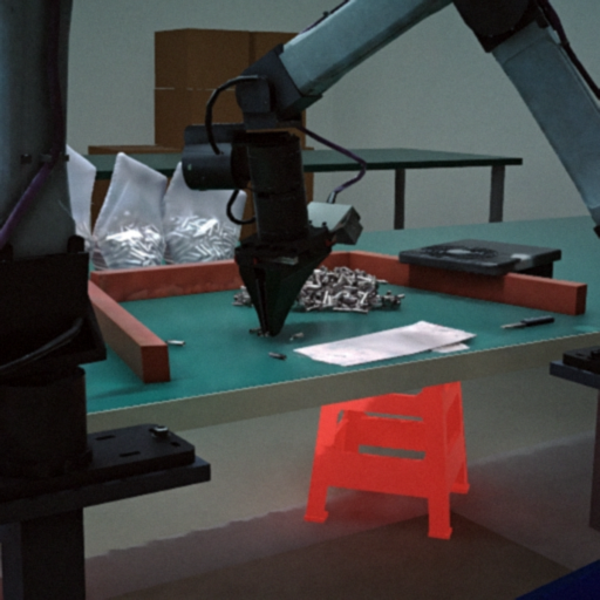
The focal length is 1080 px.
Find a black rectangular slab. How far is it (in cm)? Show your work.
Location: (502, 257)
Endpoints: (413, 249), (553, 264)
Apparent size = sqrt((553 - 413)^2 + (264 - 249)^2) = 141 px
Actual size: about 20.0 cm
Depth = focal length * actual size / apparent size = 1080 * 20.0 / 141 = 153.2 cm
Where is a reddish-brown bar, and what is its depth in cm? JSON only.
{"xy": [141, 341], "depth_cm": 100.2}
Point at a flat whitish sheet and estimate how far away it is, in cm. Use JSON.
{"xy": [360, 350], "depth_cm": 112.1}
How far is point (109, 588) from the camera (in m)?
2.193
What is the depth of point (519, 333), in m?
1.225
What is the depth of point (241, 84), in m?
1.112
